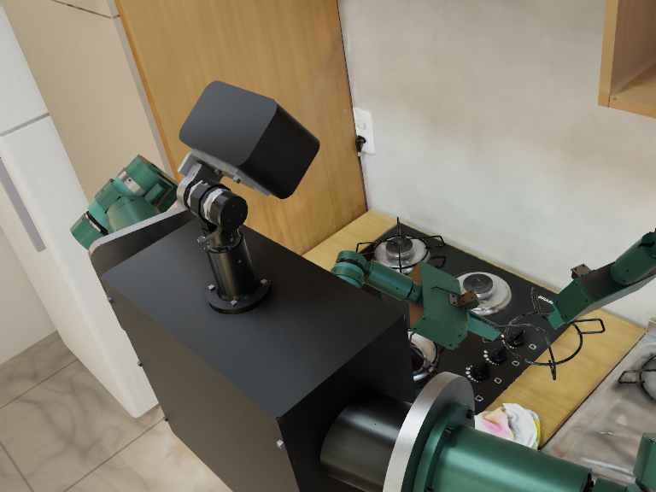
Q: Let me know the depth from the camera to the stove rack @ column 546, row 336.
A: About 122 cm
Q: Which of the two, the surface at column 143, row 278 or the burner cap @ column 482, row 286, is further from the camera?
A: The burner cap @ column 482, row 286
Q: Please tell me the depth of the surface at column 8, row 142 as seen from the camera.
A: About 185 cm
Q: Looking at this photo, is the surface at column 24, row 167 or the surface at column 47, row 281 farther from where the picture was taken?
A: The surface at column 47, row 281
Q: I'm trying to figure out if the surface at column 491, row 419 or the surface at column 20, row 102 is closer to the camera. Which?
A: The surface at column 491, row 419
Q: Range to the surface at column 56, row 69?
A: About 161 cm
